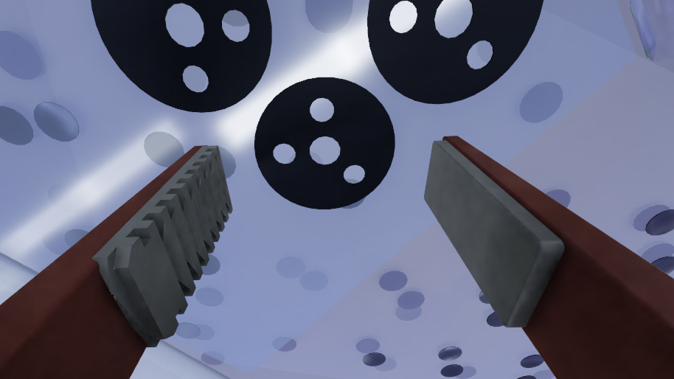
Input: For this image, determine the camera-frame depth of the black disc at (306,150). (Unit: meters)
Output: 0.091 m
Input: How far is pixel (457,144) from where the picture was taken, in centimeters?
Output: 6.8 cm
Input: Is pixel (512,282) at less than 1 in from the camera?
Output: no
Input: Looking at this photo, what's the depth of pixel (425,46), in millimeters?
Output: 78 mm
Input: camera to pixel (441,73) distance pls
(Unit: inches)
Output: 3.2 in
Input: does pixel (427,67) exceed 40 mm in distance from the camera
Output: yes
